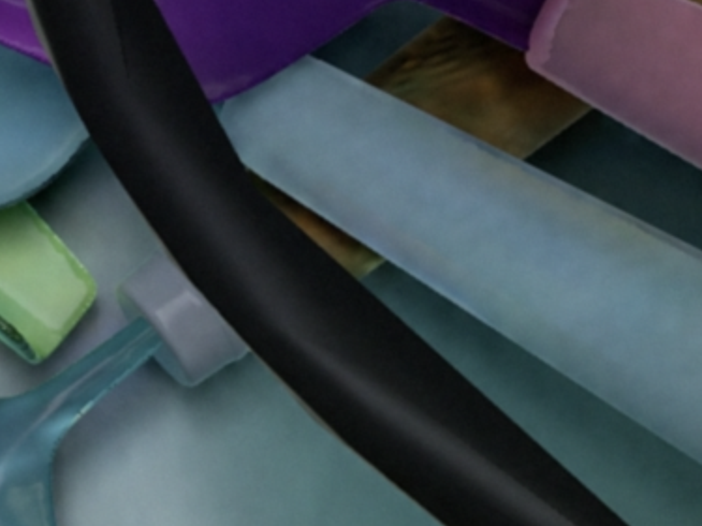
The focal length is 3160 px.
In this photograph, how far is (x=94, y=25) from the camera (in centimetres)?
18.1

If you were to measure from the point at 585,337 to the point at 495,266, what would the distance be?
1.4 cm

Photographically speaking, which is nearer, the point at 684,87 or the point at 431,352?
the point at 431,352

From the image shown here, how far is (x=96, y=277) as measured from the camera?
0.42m

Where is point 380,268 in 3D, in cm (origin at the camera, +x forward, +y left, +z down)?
(42.7, -0.4, 0.1)

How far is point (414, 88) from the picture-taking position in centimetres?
40.7

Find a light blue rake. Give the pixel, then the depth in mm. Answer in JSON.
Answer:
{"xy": [585, 281], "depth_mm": 375}

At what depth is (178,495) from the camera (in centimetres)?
41.9

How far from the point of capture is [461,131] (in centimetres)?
38.9

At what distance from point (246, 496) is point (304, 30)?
6.6cm

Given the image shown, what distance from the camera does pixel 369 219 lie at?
386mm

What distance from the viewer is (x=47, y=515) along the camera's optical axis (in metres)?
0.40

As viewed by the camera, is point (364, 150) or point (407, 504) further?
point (407, 504)

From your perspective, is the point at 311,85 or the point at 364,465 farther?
the point at 364,465

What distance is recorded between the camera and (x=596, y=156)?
431mm

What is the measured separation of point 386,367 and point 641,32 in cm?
22.8

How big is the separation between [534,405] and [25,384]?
0.224ft

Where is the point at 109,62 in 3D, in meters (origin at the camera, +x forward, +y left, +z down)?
(0.180, 0.014, -0.011)
